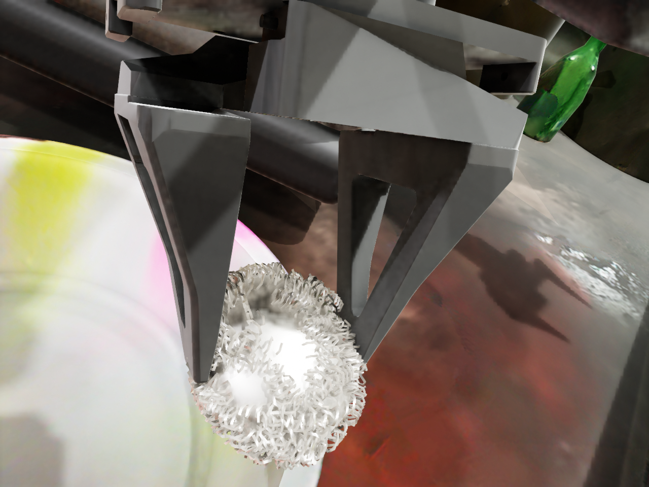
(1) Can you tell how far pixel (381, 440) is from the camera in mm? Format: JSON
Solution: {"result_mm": 364}
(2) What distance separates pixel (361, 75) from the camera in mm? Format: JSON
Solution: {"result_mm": 105}
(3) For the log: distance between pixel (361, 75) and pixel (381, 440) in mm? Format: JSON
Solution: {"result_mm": 317}
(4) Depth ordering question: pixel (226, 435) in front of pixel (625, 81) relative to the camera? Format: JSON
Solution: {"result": true}
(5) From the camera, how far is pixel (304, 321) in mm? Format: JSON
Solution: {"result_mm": 152}
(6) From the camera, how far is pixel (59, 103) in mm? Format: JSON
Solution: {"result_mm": 542}
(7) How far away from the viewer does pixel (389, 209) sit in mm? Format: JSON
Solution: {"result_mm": 622}
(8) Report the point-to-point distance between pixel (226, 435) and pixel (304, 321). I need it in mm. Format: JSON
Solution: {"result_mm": 39}
